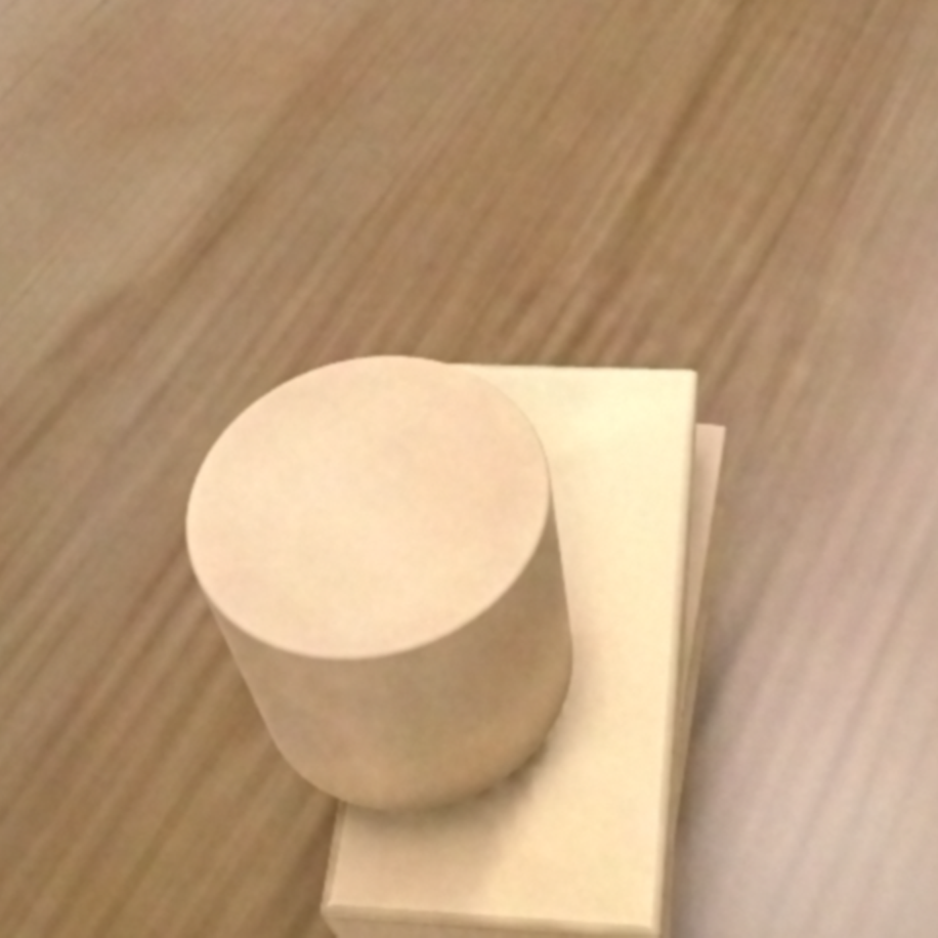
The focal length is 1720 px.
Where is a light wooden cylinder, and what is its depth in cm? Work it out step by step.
Position in the image: (411, 477)
Edges: (303, 373), (497, 781)
Apparent span = √((497 − 303)² + (781 − 373)²) = 452 px
True span ≈ 4.0 cm
Depth = focal length × true span ÷ apparent span = 1720 × 4.0 ÷ 452 = 15.2 cm
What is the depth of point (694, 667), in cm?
18.4
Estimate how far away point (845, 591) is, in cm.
23.0
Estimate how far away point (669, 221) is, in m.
0.27
